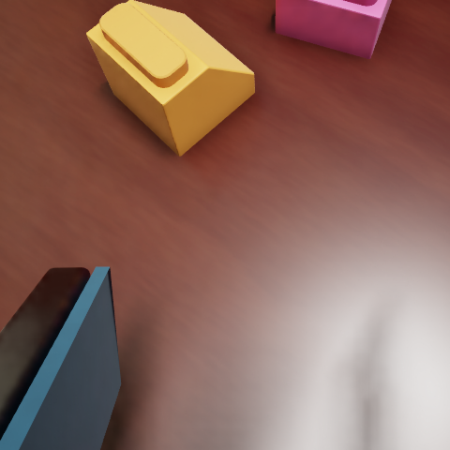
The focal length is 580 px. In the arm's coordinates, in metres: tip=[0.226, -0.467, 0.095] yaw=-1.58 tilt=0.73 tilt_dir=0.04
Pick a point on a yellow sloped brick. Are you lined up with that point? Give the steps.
Yellow sloped brick: pixel (195, 73)
Spot straight below the gripper: (283, 375)
Offset right in the image ≈ -0.022 m
Offset up in the image ≈ 0.072 m
Image right, in the arm's axes = (cos(yaw), sin(yaw)) = (cos(-1.58), sin(-1.58)) = (-0.009, -1.000)
Image up, in the arm's axes = (-sin(yaw), cos(yaw)) = (1.000, -0.009)
Move = offset right · image right + offset up · image up = -0.022 · (-0.009, -1.000) + 0.072 · (1.000, -0.009) = (0.072, 0.021) m
Goal = tip + move = (0.226, -0.467) + (0.072, 0.021) = (0.298, -0.446) m
Distance to move = √(0.072² + 0.021²) = 0.075 m
Lined up (within 0.02 m)? 0.075 ≥ 0.02, so no
